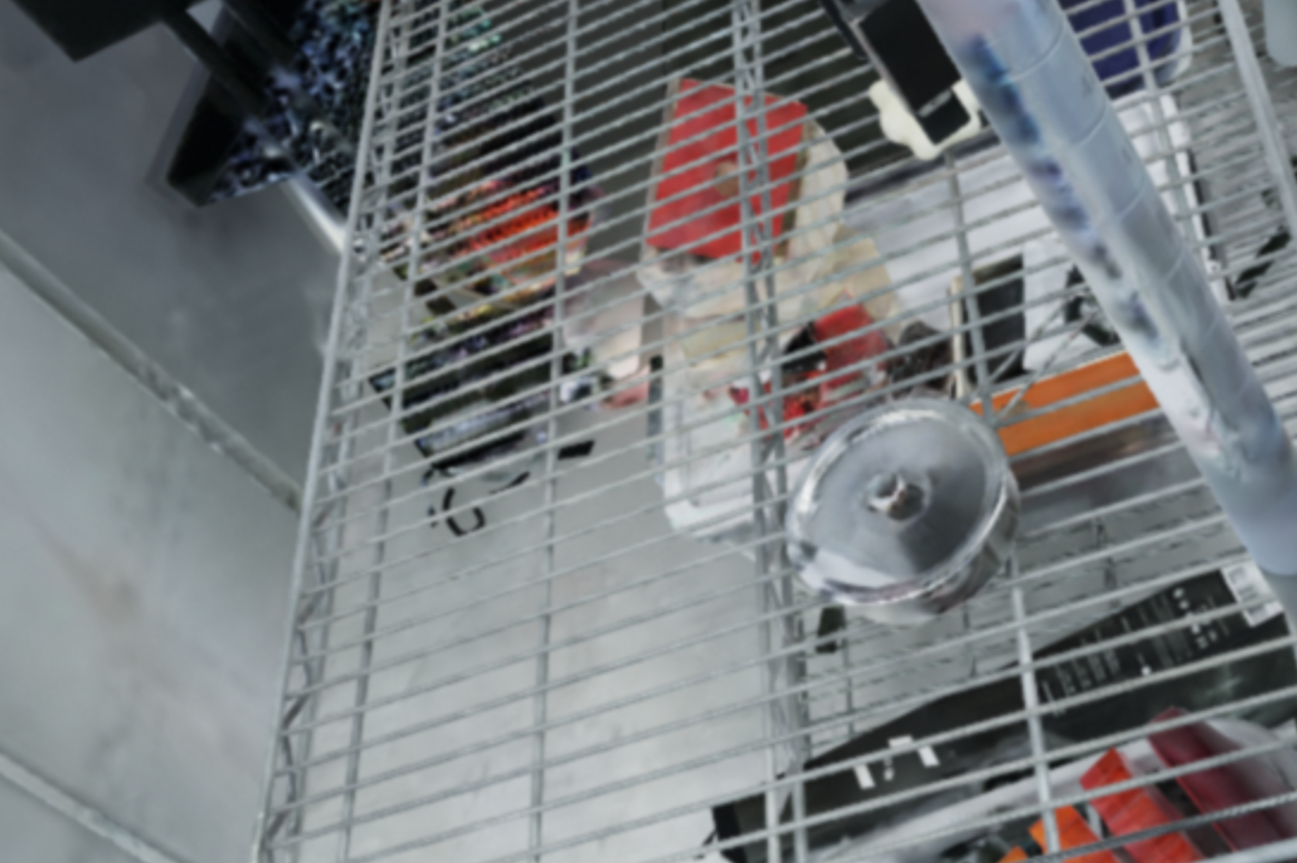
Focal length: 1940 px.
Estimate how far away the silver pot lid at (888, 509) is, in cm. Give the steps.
Actual span ≈ 10.0 cm
Edge pixels: (810, 587), (981, 417)
Span in the image = √((981 − 810)² + (587 − 417)²) = 241 px
Depth = focal length × actual span / span in the image = 1940 × 10.0 / 241 = 80.5 cm
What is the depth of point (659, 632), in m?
1.841
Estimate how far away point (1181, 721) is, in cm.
71.2
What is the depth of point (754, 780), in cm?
168.3
